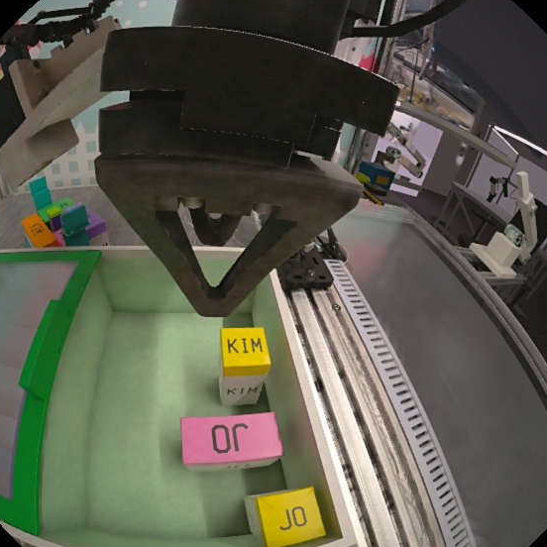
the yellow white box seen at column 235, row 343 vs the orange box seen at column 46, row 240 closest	yellow white box
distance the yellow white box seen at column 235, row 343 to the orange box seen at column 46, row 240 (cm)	28
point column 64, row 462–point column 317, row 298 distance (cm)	32
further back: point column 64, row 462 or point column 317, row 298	point column 317, row 298
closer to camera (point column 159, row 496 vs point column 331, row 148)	point column 331, row 148
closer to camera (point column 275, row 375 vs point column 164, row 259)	point column 164, row 259
